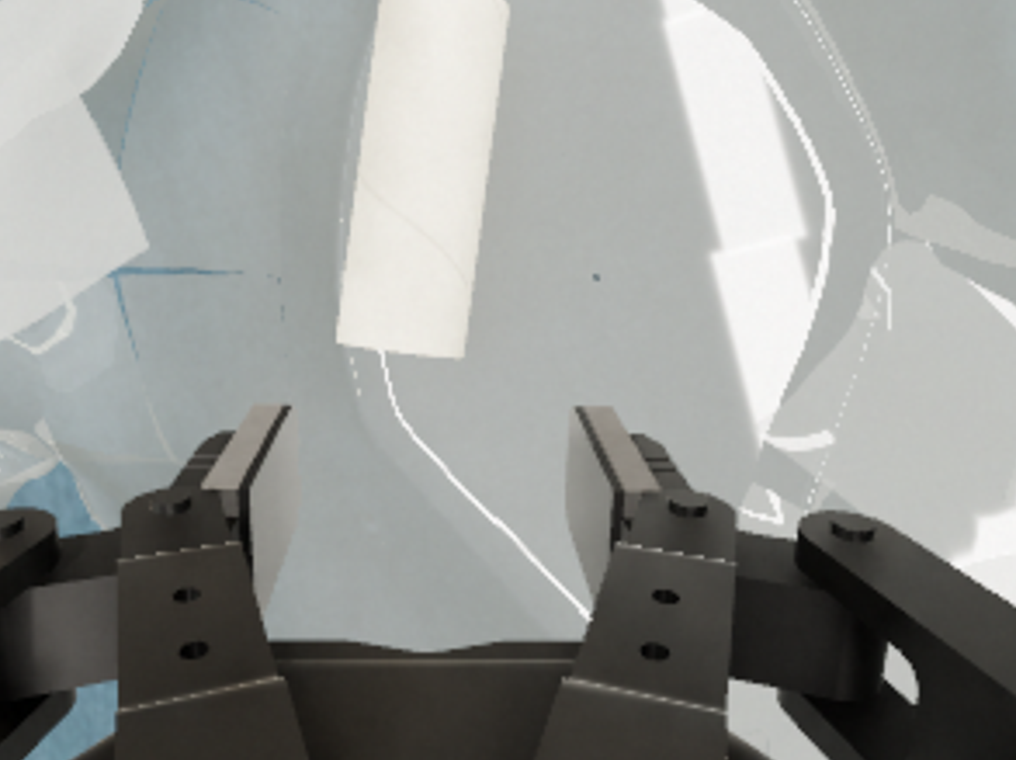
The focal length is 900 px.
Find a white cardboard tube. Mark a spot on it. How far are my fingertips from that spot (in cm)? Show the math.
Where the fingertips would meet: at (432, 468), depth ≈ 15.3 cm
White cardboard tube: at (452, 133), depth ≈ 25.7 cm
Ahead = object depth − fingertip depth = 25.7 − 15.3 = 10.4 cm
Right of the fingertips ≈ 0.3 cm
Down from the fingertips ≈ -8.1 cm
Distance = √(ahead² + right² + down²) = √(10.4² + 0.3² + (-8.1)²) = 13.2 cm
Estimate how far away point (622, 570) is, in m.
0.09
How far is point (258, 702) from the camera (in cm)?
6.4
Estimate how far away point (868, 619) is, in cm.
9.6
